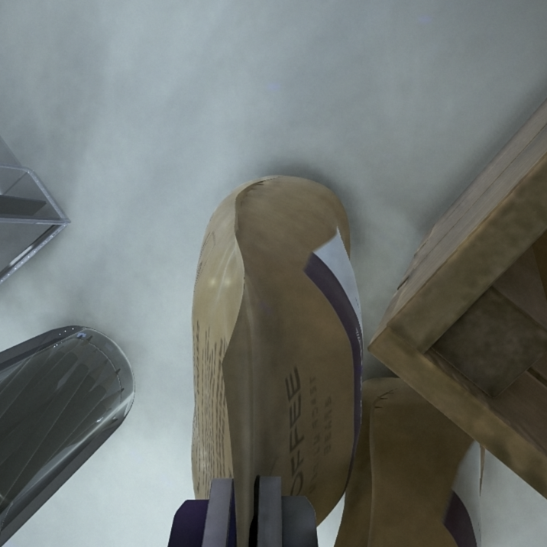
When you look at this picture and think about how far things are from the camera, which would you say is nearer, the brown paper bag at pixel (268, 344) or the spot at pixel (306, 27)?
The brown paper bag at pixel (268, 344).
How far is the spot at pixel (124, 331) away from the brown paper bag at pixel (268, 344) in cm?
About 21.0 cm.
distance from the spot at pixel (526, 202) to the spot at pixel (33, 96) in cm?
About 27.2 cm.
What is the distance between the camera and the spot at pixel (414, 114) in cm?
About 26.9 cm.
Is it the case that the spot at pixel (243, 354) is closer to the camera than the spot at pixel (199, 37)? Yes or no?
Yes.
